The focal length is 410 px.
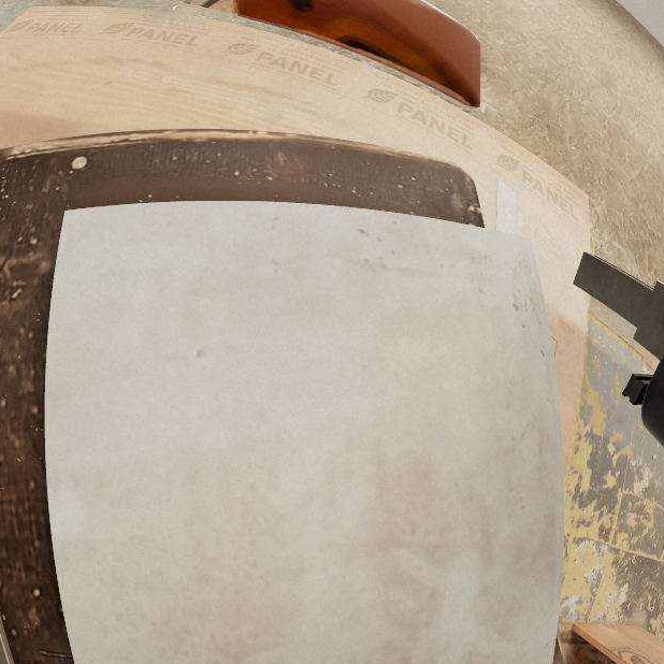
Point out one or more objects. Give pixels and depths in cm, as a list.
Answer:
- small board (255, 384): 15.7 cm

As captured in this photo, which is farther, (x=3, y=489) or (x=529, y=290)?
(x=529, y=290)

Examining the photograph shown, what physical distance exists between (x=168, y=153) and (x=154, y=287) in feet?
0.286

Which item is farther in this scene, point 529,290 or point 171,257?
point 529,290

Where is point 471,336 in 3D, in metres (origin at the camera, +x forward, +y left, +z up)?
(0.190, -0.066, -0.001)

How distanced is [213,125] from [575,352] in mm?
932

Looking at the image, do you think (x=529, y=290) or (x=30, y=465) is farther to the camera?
(x=529, y=290)

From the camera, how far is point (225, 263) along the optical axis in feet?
0.550

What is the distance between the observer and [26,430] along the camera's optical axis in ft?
0.461

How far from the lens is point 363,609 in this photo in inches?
5.58

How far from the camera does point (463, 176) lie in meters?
0.242

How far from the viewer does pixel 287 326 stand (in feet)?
0.548

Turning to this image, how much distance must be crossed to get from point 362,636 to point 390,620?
0.014 meters

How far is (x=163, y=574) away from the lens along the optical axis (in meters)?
0.126

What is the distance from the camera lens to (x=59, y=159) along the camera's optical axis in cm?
17.9

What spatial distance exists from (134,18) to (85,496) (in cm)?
124.9

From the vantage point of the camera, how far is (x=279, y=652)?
0.128 m

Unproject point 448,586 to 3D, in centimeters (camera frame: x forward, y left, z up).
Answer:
(15.4, -5.4, -11.0)
